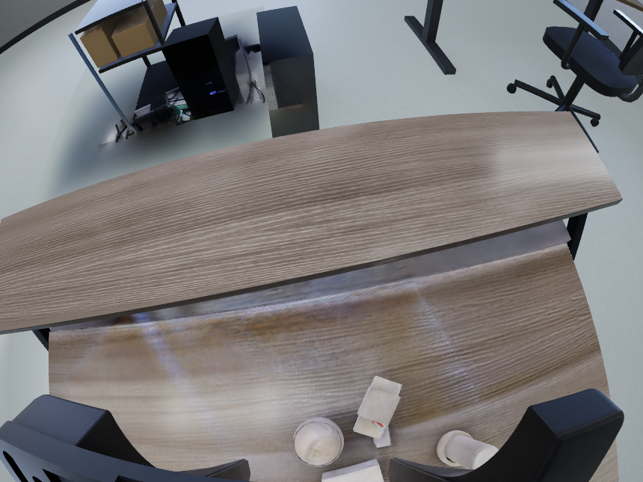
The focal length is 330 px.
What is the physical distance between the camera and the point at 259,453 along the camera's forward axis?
1.043ft

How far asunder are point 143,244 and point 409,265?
0.298 metres

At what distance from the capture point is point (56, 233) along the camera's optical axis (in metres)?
0.295

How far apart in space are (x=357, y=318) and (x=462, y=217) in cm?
17.3

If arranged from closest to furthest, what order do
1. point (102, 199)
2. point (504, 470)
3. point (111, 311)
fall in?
point (504, 470) < point (111, 311) < point (102, 199)

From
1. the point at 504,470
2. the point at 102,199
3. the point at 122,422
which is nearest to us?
the point at 504,470

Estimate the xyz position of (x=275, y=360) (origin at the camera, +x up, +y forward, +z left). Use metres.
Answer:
(-0.138, 0.364, 0.052)

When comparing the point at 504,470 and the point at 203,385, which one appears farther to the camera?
the point at 203,385

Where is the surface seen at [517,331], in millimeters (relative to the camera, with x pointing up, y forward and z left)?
(-113, 361, -249)

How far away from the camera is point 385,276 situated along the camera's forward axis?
0.392 m

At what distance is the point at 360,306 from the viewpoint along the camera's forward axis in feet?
1.268

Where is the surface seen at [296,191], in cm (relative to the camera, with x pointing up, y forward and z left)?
(4.5, 29.8, 2.2)

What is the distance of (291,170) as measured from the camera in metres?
0.308

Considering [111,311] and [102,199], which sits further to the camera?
[102,199]

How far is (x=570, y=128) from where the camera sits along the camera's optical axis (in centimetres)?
32.6

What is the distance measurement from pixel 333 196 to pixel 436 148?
0.392 ft

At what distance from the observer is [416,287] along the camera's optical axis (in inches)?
15.47

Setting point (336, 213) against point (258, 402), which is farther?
point (258, 402)

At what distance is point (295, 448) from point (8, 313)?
1.161 ft

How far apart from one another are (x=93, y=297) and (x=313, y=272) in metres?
0.212

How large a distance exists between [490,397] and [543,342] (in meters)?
0.104

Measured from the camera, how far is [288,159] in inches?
12.34

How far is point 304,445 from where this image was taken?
0.258 m
